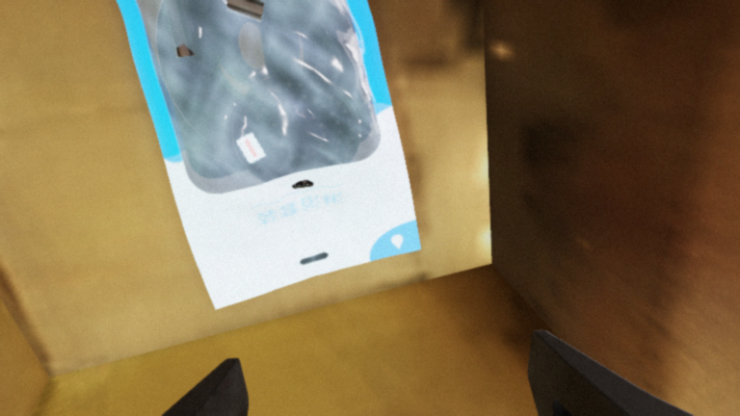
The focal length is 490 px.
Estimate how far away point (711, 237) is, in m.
0.229
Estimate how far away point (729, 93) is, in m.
0.204
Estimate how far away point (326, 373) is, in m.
0.372
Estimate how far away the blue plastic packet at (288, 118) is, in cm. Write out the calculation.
Physical span: about 15.6 cm
Edges: (162, 155), (388, 90)
Span in the image = sqrt((388 - 162)^2 + (155 - 90)^2) = 235 px
Depth = focal length * physical span / span in the image = 490 * 15.6 / 235 = 32.5 cm
